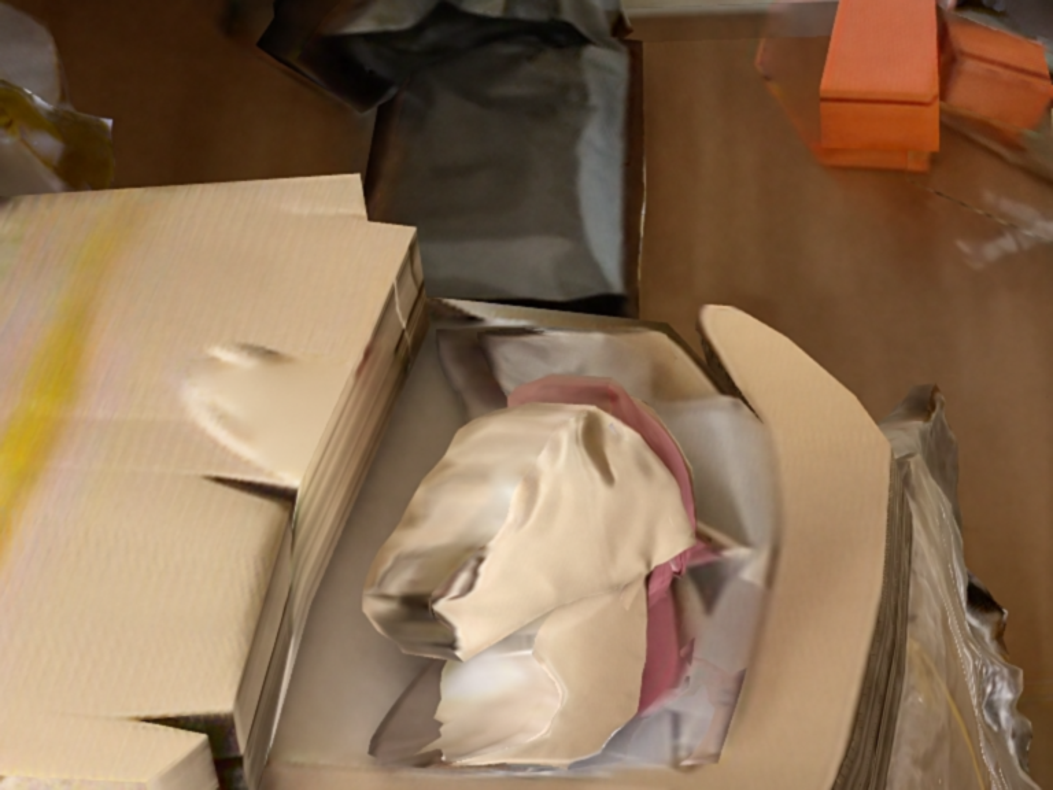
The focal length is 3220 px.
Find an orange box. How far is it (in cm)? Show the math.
Position in the image: (882, 102)
Endpoints: (822, 76), (937, 76)
Apparent size = 937 - 822 = 115 px
Real size ≈ 11.9 cm
Distance from the camera = focal length × real size / apparent size = 3220 × 11.9 / 115 = 333.2 cm
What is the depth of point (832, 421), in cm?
200.9
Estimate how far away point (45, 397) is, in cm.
196.1
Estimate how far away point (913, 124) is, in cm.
334.6
